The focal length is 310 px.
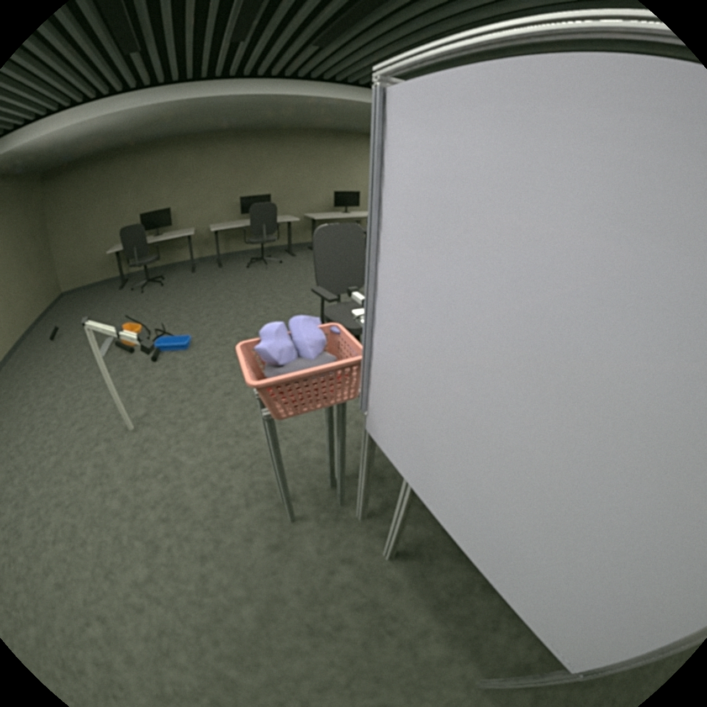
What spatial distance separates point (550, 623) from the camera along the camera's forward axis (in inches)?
15.64

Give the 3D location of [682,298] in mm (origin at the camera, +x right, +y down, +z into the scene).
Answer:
(356, -59, 198)

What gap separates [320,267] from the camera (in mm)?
2254

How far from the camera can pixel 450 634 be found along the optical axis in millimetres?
890

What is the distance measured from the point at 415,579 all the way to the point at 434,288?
4.189ft

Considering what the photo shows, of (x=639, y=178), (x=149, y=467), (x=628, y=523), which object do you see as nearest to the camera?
(x=639, y=178)

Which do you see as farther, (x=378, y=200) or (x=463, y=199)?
(x=378, y=200)

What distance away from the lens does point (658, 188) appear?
0.613 ft

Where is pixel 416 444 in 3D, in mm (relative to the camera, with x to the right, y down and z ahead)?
(163, 237, 780)

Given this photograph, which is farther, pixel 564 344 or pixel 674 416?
pixel 564 344

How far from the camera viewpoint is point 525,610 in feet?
1.534

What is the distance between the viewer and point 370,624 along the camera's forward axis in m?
0.955

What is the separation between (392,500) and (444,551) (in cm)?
39.3

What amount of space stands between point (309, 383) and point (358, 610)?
3.321ft

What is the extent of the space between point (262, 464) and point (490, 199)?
5.657 ft

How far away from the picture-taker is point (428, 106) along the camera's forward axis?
1.467 ft

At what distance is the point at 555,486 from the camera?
1.326 ft
